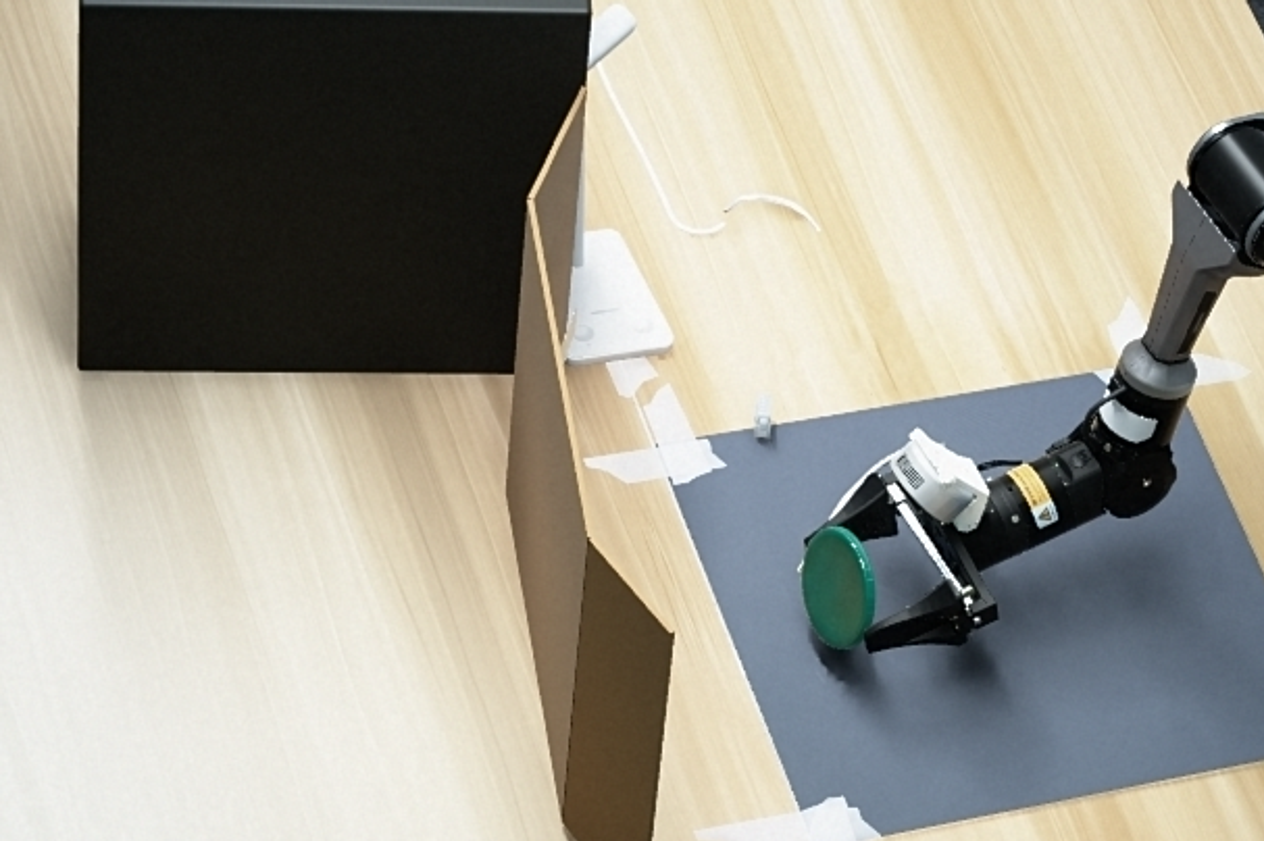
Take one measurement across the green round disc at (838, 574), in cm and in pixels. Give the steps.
Actual span ≈ 8.8 cm
Edge pixels: (838, 527), (838, 648)
Apparent span = 648 - 527 = 121 px
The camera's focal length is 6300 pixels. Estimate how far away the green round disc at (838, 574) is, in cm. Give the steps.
Distance = focal length * actual span / apparent span = 6300 * 8.8 / 121 = 458.2 cm
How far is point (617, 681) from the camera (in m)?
4.236
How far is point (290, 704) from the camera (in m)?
4.463
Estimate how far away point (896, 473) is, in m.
4.438
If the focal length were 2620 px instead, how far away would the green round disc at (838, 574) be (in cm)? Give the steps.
Distance = focal length * actual span / apparent span = 2620 * 8.8 / 121 = 190.5 cm
